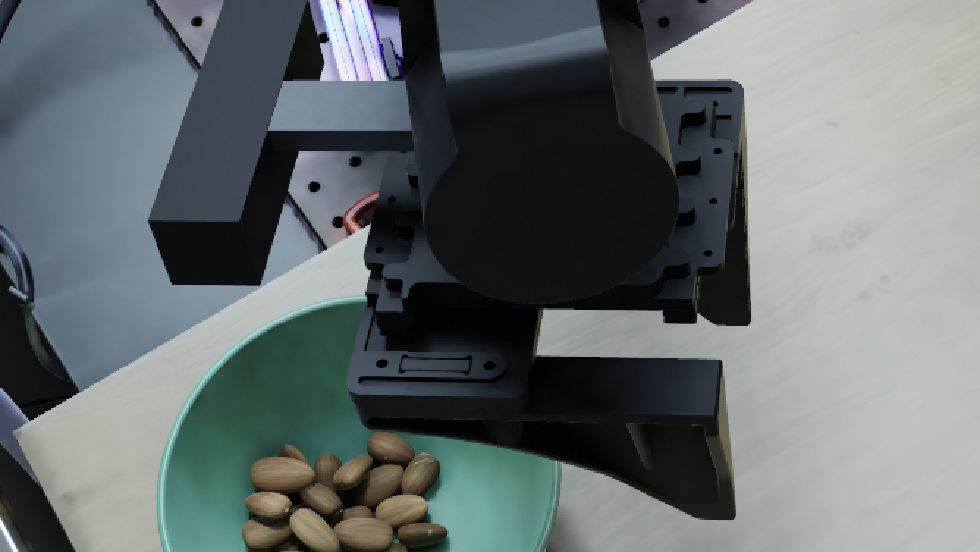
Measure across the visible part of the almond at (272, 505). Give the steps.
Physical size ≈ 1.8 cm
Edges: (246, 505), (291, 505)
Apparent size = 291 - 246 = 45 px
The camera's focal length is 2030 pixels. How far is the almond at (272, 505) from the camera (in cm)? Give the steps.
Depth = focal length * physical size / apparent size = 2030 * 1.8 / 45 = 81.2 cm
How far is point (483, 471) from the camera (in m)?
0.81
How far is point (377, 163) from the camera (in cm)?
106.3
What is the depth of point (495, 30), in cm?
43.0
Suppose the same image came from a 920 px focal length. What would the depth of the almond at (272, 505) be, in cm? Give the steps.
Depth = focal length * physical size / apparent size = 920 * 1.8 / 45 = 36.8 cm
